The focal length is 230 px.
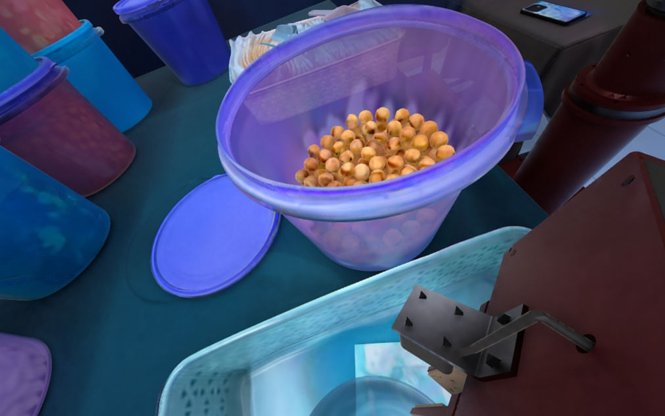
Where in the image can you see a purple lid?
[223,239]

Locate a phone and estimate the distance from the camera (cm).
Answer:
(565, 15), 68.2 cm

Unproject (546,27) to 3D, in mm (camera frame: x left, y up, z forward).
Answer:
(-635, 536, 689)

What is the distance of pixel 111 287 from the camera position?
34.1 centimetres

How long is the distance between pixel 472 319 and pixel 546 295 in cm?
3.0

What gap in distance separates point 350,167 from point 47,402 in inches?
17.61

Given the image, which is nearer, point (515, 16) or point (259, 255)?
point (259, 255)

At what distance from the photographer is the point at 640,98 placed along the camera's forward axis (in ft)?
1.20

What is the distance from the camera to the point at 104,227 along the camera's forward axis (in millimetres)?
396

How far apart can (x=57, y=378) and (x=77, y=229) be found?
19.5 centimetres

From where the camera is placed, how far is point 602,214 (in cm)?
8.0

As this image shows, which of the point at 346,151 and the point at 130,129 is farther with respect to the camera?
the point at 130,129

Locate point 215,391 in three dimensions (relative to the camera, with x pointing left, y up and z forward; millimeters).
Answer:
(108, -168, 212)

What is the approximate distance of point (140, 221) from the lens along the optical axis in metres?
0.40

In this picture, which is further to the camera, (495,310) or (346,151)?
(346,151)

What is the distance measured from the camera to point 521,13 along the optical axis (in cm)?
75.3

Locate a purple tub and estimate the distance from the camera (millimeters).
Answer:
(191,55), 590 millimeters

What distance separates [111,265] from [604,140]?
869 millimetres

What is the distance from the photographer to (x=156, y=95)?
68.7 centimetres

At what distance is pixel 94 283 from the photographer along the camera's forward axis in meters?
0.35
